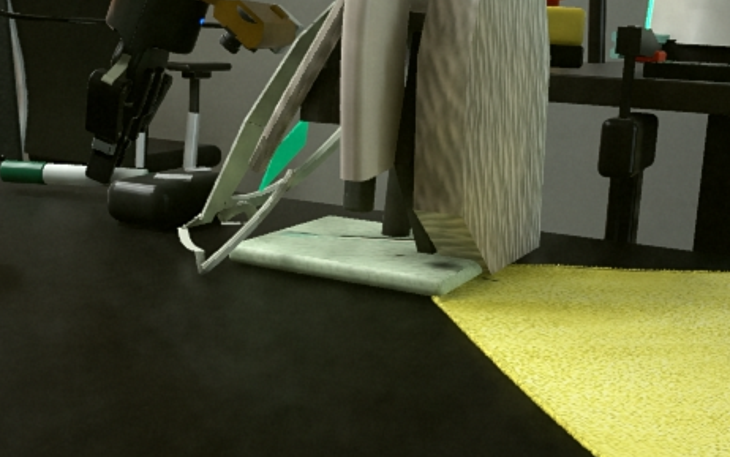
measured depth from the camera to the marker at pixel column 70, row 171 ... 32.5 inches
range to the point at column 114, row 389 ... 15.9 inches
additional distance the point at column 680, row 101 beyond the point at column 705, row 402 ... 15.3 inches
